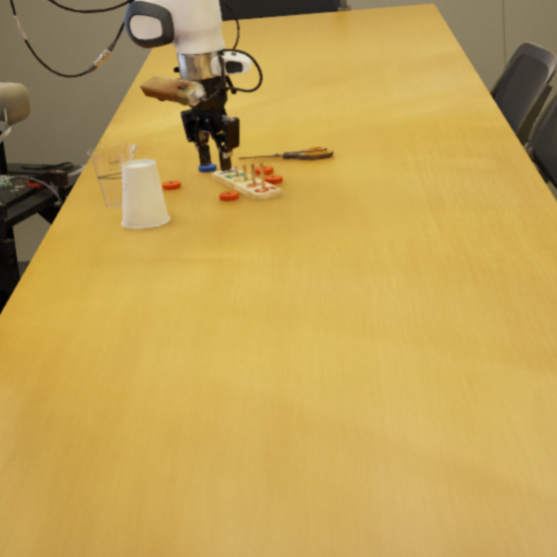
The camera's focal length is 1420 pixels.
Quick one: depth of the white paper cup near (139,210), in m?
Close to 2.5 metres.

The beige rounded box near (9,111) or the point at (276,40): which one is farther away from the camera?
The point at (276,40), I'd say.

What distance separates the beige rounded box near (9,111) from the wooden number peg board near (239,178), in m?
About 0.6 metres, straight-line.

Where along the depth axis is the point at (162,62), counting from the camera, in m?
It's roughly 4.1 metres from the lens.

How much distance separates the camera from the wooden number peg board near (239,178), in m?
Somewhere near 2.8 metres.

Report the depth value at the point at (383,302). Answer in m.
About 2.1 metres from the camera.

How far is it from the white paper cup near (139,210) over to the point at (162,62), in m?
About 1.7 metres apart.

Which object, the point at (175,10) or the point at (447,493), has more distance to the camera?
I'd go with the point at (175,10).

